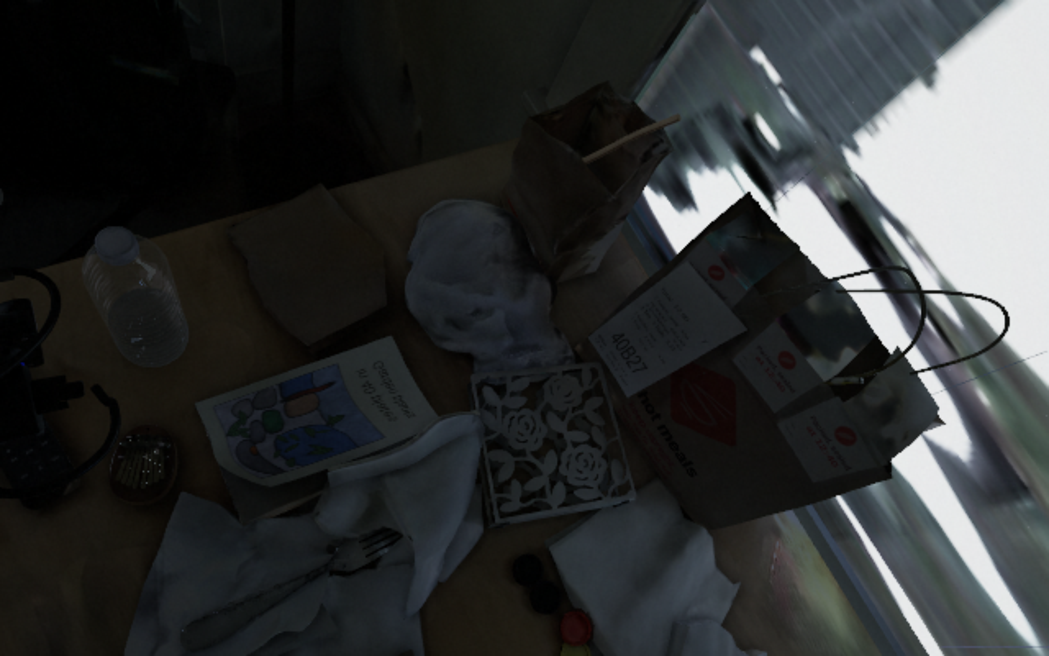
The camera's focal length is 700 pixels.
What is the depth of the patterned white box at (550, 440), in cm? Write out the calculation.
Physical size ≈ 15.9 cm
Opposite edges: (540, 367), (562, 514)
Size in the image = √((562 - 540)² + (514 - 367)²) = 149 px
Distance from the camera = focal length · physical size / size in the image = 700 · 15.9 / 149 = 74.7 cm
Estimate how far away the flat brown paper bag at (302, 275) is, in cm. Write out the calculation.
Physical size ≈ 13.7 cm
Opposite edges: (259, 297), (373, 240)
Size in the image = √((373 - 259)² + (297 - 240)²) = 127 px
Distance from the camera = focal length · physical size / size in the image = 700 · 13.7 / 127 = 75.5 cm
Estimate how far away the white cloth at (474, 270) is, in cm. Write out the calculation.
Physical size ≈ 20.9 cm
Opposite edges: (456, 198), (500, 370)
Size in the image = √((500 - 456)² + (370 - 198)²) = 178 px
Distance from the camera = focal length · physical size / size in the image = 700 · 20.9 / 178 = 82.2 cm
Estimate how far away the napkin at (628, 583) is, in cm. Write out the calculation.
Physical size ≈ 16.5 cm
Opposite edges: (580, 612), (709, 536)
Size in the image = √((709 - 580)² + (612 - 536)²) = 150 px
Distance from the camera = focal length · physical size / size in the image = 700 · 16.5 / 150 = 77.0 cm
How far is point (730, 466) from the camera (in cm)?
69.8
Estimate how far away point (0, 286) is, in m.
0.668
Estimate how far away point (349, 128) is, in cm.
172.8
